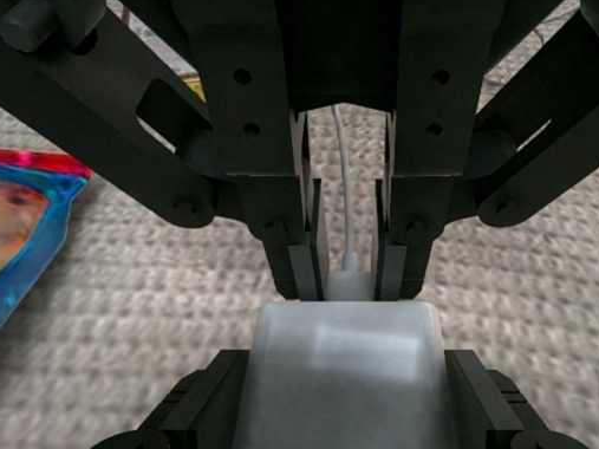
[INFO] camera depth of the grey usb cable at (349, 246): 142 millimeters.
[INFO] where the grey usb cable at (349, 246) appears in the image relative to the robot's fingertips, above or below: Above.
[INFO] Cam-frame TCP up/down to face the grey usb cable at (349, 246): Up.
